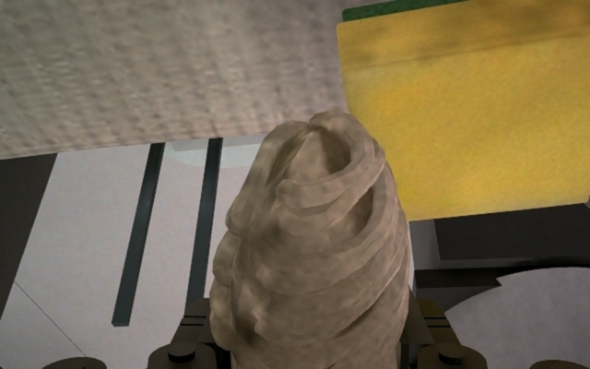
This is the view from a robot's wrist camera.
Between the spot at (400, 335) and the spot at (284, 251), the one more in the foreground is the spot at (284, 251).
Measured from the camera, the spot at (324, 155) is 10 centimetres away.
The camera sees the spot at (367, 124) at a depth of 17 centimetres.
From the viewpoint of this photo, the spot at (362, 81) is 16 centimetres away.
